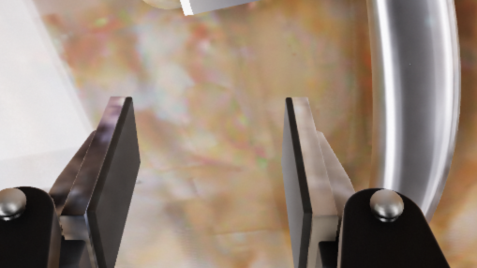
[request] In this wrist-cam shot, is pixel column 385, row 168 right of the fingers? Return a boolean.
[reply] True
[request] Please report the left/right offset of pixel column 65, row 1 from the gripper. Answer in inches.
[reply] Left 2.2 inches.
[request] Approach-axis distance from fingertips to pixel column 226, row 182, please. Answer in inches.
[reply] 3.1 inches.
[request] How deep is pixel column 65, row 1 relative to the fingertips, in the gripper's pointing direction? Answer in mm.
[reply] 80 millimeters.
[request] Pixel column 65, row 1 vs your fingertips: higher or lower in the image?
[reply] Higher.
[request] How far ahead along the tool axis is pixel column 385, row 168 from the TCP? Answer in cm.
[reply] 4.5 centimeters.
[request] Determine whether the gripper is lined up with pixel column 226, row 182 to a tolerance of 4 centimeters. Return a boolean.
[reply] False
